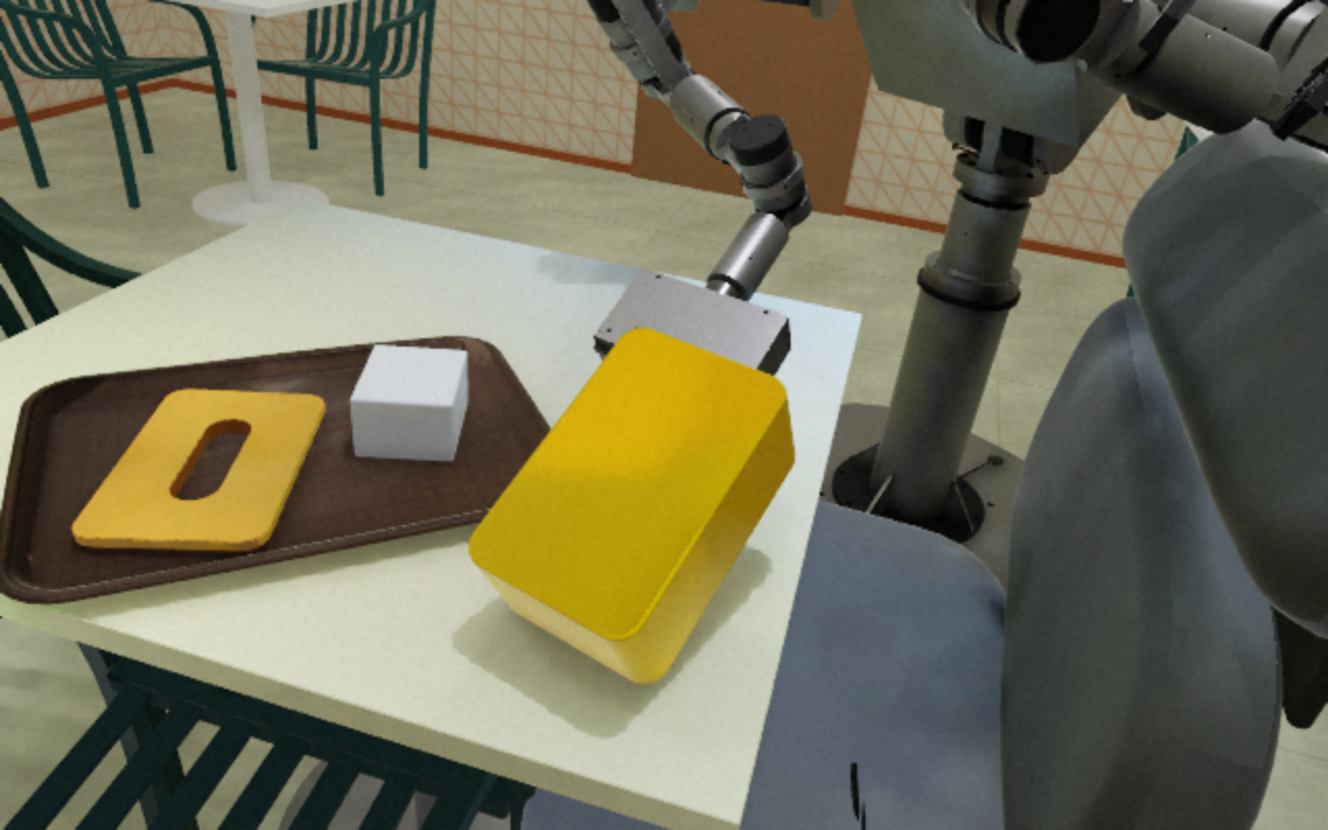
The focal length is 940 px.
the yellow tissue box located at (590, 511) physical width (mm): 156
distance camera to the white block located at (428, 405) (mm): 779
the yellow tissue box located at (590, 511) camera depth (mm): 606
